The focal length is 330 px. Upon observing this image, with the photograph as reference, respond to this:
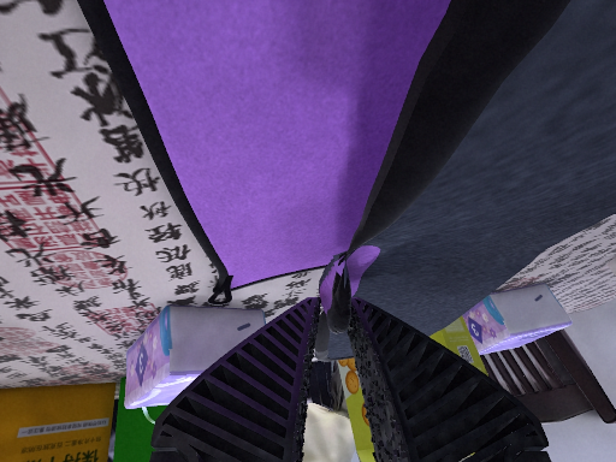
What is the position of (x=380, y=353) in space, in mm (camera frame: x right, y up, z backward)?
(16, -27, -74)

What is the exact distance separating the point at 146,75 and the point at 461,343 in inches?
14.83

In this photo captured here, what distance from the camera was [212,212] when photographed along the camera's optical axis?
0.176 metres

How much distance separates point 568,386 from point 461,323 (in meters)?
0.695

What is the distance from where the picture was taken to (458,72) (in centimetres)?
2.5

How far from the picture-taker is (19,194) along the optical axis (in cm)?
14.8

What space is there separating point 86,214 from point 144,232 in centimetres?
3.1

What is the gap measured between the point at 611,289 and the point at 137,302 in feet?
2.563

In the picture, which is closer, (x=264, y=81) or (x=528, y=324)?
(x=264, y=81)

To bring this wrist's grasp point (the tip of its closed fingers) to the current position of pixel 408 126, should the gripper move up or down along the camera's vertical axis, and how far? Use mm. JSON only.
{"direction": "up", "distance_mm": 29}

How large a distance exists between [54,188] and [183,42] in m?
0.096

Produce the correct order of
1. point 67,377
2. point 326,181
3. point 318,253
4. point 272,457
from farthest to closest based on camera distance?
point 67,377
point 318,253
point 326,181
point 272,457

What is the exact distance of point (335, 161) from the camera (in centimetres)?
16.1

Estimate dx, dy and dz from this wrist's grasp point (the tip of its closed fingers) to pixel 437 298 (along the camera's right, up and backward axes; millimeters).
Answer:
(44, -9, -31)

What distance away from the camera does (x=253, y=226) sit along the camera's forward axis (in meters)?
0.195

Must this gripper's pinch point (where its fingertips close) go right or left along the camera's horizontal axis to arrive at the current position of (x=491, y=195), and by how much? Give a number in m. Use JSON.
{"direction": "right", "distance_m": 0.023}

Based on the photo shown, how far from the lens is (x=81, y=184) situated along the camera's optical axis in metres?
0.150

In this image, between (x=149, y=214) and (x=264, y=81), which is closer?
(x=264, y=81)

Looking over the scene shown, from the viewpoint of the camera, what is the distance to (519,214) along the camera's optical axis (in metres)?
0.068

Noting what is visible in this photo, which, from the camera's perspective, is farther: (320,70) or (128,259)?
(128,259)

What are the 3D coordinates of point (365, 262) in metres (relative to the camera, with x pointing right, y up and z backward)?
(0.016, -0.009, -0.089)

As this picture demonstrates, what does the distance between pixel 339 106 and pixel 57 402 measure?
49.0 centimetres

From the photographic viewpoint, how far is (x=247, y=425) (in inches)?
2.36

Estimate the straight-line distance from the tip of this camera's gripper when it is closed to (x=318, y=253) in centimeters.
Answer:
14.3

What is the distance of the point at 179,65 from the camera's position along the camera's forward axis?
0.360 ft

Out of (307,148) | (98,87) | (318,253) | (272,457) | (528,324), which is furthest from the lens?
(528,324)

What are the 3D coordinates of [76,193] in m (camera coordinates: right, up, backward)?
(-0.108, 0.018, -0.154)
